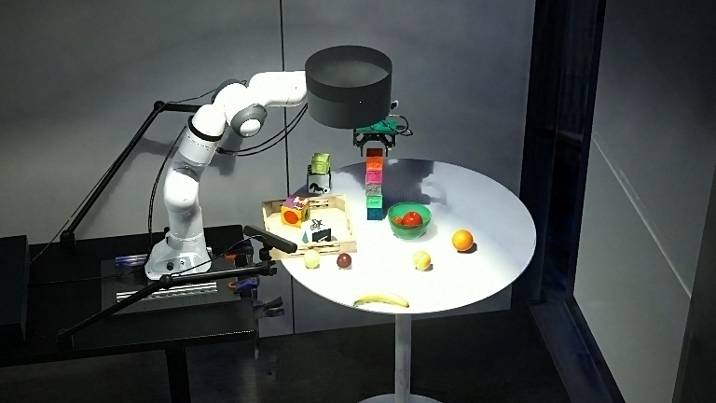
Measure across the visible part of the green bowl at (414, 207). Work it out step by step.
Physical span ≈ 14.3 cm
Edge pixels: (388, 221), (430, 221)
Apparent span = 430 − 388 = 42 px
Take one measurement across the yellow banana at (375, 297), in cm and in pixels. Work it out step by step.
Physical span ≈ 15.6 cm
Edge pixels: (355, 297), (403, 298)
Apparent span = √((403 − 355)² + (298 − 297)²) = 48 px
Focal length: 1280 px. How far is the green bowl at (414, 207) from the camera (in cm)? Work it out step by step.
Depth = focal length × physical span / apparent span = 1280 × 14.3 / 42 = 435.8 cm
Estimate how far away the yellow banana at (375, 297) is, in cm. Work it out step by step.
Depth = focal length × physical span / apparent span = 1280 × 15.6 / 48 = 416.0 cm
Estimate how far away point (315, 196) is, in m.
4.69
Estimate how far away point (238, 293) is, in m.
4.32
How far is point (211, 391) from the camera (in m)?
5.38
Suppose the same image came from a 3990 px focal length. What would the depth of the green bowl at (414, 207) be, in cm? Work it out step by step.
Depth = focal length × physical span / apparent span = 3990 × 14.3 / 42 = 1358.5 cm
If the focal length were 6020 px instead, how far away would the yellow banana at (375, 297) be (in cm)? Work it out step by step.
Depth = focal length × physical span / apparent span = 6020 × 15.6 / 48 = 1956.5 cm
